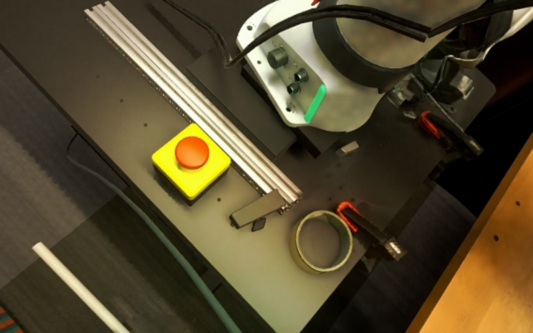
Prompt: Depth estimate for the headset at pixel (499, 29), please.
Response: 50.4 centimeters, roughly.

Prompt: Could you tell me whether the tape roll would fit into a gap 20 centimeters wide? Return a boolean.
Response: True

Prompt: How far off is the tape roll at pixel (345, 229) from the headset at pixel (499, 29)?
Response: Roughly 37.5 centimeters in a straight line.

